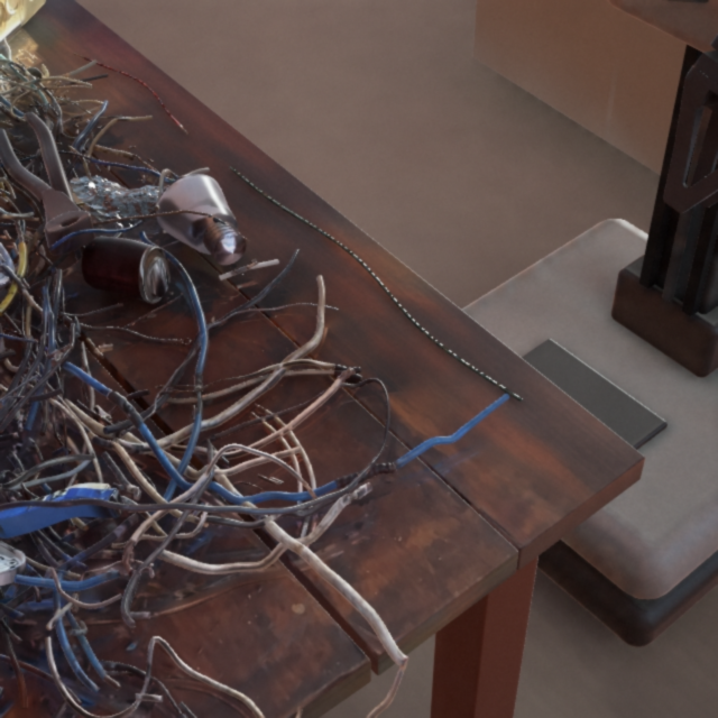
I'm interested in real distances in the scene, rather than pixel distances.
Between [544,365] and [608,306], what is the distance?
0.500 ft

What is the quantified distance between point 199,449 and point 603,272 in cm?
107.3

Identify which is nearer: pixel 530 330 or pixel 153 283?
pixel 153 283

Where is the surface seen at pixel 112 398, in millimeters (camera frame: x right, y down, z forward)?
(-151, 24, 778)

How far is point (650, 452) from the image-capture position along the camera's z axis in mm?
1530

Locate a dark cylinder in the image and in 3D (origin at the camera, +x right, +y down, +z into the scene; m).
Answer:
(108, 254), at (-0.174, -0.073, 0.882)

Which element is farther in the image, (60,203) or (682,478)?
(682,478)

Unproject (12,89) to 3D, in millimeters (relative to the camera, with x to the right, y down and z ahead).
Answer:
(-288, -224, 1057)

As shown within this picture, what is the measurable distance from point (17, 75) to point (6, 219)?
0.183m

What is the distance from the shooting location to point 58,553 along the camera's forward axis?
72.8 cm

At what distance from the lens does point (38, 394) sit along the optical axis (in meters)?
0.813

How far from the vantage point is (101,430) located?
810 millimetres

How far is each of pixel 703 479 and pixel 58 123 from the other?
87.3 cm

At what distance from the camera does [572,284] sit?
1743mm

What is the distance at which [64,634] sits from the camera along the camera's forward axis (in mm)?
682

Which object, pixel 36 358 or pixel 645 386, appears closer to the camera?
pixel 36 358

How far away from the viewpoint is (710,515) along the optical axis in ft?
4.823

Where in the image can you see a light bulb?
[189, 227]

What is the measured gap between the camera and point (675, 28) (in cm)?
122.1
